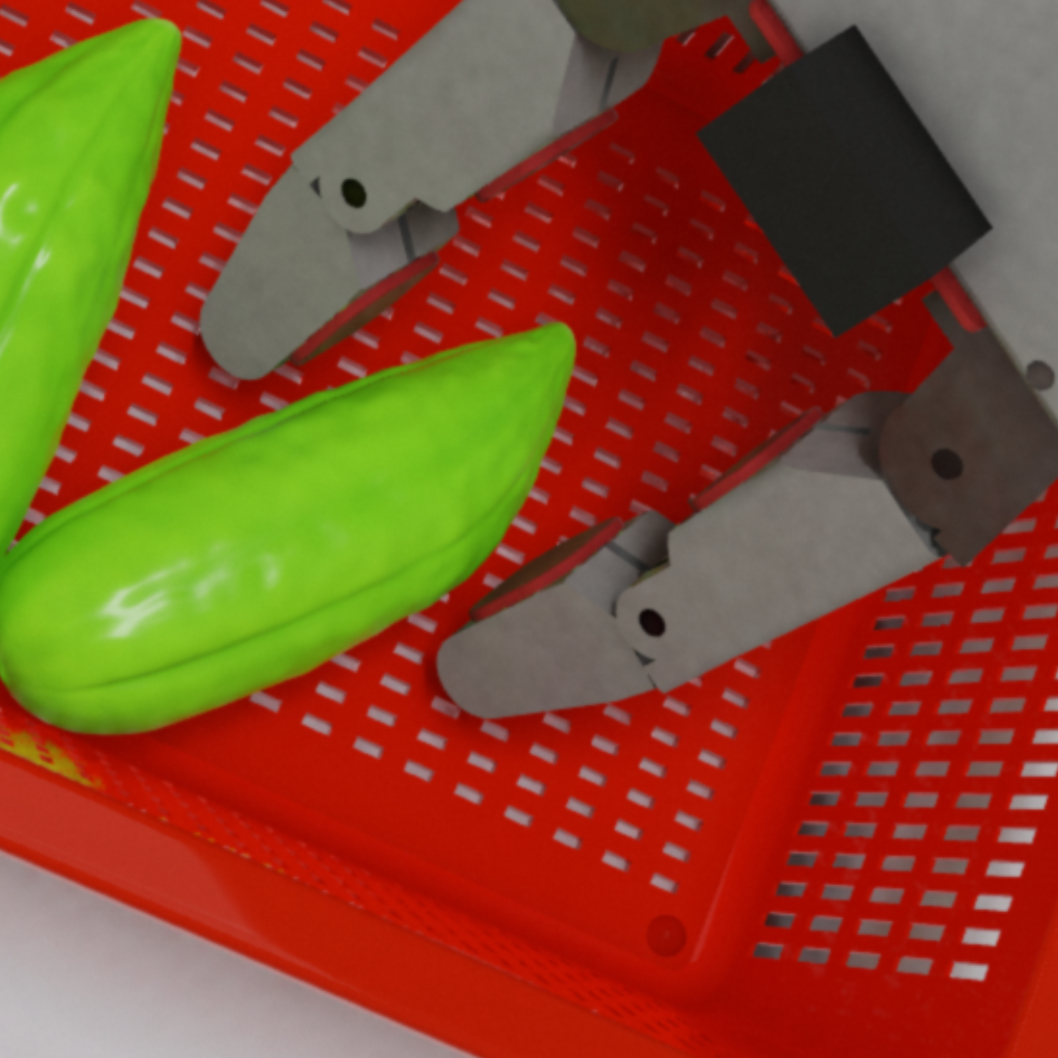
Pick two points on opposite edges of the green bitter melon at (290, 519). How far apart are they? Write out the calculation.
Actual size ≈ 4.9 cm
Endpoints: (250, 419), (345, 651)
Size in pixels = sqrt((345 - 250)^2 + (651 - 419)^2) = 251 px
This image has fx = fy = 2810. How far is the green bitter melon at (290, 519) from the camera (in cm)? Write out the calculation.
Depth = focal length * actual size / size in pixels = 2810 * 4.9 / 251 = 54.9 cm
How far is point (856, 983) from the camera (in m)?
0.555
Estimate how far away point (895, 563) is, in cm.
49.8
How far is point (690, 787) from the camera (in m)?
0.610
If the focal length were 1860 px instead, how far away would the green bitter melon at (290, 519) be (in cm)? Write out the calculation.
Depth = focal length * actual size / size in pixels = 1860 * 4.9 / 251 = 36.3 cm
